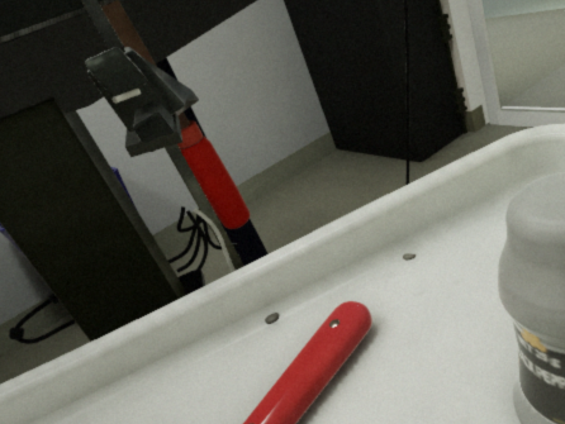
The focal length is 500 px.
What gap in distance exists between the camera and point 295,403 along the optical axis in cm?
16.9

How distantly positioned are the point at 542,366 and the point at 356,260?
12.3 centimetres

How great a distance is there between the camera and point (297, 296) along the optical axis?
0.23 meters

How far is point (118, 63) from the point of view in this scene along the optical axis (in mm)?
216

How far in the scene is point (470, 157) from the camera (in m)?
0.24

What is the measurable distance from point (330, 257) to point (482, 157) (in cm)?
9.0

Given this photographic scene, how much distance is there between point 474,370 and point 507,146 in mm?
125

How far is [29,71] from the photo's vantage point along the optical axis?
31.9cm

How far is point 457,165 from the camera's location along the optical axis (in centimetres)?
23.8

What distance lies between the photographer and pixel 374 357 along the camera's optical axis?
0.606 feet

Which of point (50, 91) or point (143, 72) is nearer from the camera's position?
point (143, 72)

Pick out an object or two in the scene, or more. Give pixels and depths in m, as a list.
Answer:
- knife [284,414]: 0.166 m

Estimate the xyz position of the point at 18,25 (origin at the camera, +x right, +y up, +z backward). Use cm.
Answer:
(-11.4, 8.1, -24.0)

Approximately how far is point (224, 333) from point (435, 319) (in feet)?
0.32

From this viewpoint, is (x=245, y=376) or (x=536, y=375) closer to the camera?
(x=536, y=375)

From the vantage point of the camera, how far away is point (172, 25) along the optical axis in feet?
1.05

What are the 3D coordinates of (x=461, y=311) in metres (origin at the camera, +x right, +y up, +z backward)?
(0.071, -0.039, -0.186)

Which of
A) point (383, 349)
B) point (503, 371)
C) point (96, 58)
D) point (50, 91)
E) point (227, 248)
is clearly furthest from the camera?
point (50, 91)
